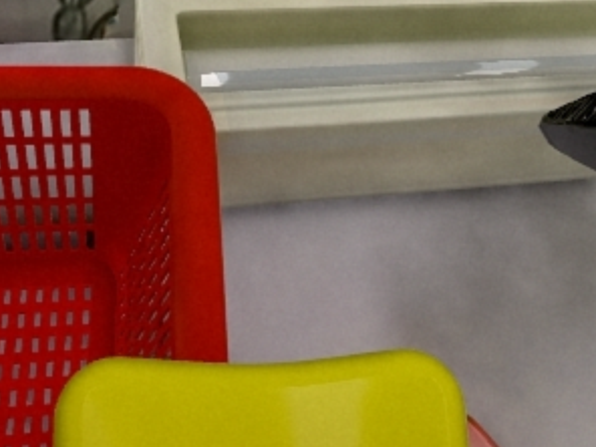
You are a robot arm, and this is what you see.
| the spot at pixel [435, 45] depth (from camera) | 0.38m |
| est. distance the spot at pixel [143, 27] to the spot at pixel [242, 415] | 0.23m |
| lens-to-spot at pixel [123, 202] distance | 0.31m |
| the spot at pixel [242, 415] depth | 0.16m |
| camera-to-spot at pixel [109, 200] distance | 0.31m |
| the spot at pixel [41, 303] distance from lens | 0.33m |
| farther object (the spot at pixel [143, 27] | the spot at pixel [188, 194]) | the spot at pixel [143, 27] |
